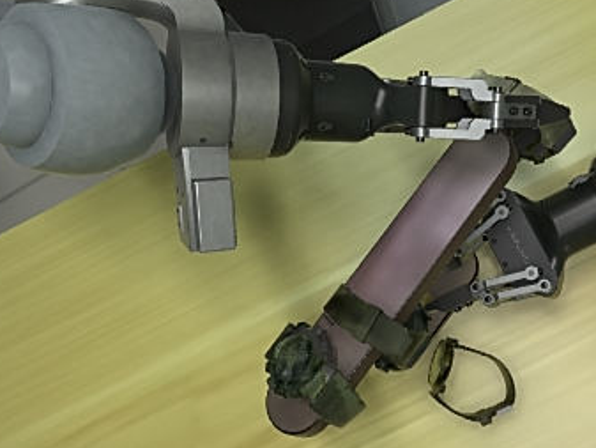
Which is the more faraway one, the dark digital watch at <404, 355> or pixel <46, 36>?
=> The dark digital watch at <404, 355>.
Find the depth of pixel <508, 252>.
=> About 53.8 cm.
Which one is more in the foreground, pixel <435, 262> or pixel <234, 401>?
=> Pixel <435, 262>.
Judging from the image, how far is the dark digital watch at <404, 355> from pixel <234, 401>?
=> About 22.9 cm.
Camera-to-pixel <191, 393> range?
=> About 66.5 cm.
